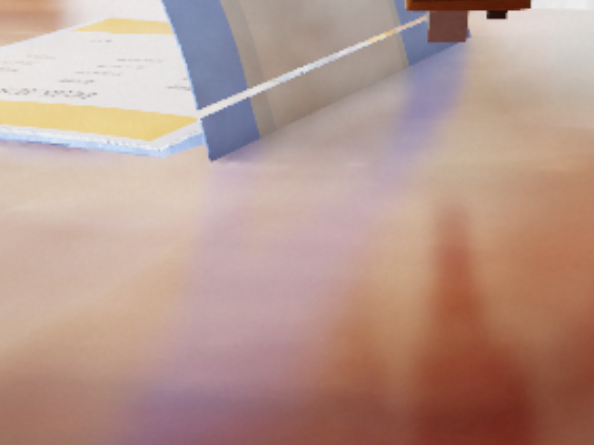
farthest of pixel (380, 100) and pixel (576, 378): pixel (380, 100)
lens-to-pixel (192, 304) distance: 17 in
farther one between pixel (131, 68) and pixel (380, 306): pixel (131, 68)
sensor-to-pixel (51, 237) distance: 20 in
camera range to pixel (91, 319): 16 in
